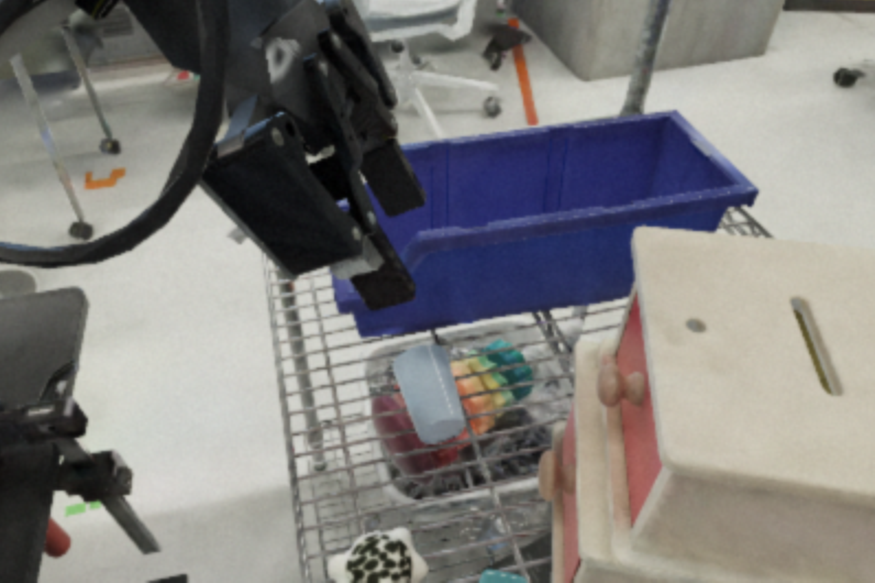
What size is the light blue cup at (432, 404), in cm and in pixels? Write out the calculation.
Actual size ≈ 7.9 cm
Endpoints: (415, 345), (443, 441)
Size in pixels = √((443 - 415)² + (441 - 345)²) = 100 px
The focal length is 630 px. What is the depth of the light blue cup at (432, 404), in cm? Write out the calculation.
Distance = focal length · actual size / size in pixels = 630 · 7.9 / 100 = 49.8 cm
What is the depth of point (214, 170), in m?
0.19
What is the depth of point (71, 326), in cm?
57.6
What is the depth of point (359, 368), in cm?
110.9
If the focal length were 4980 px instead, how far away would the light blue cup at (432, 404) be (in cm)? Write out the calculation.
Distance = focal length · actual size / size in pixels = 4980 · 7.9 / 100 = 393.4 cm
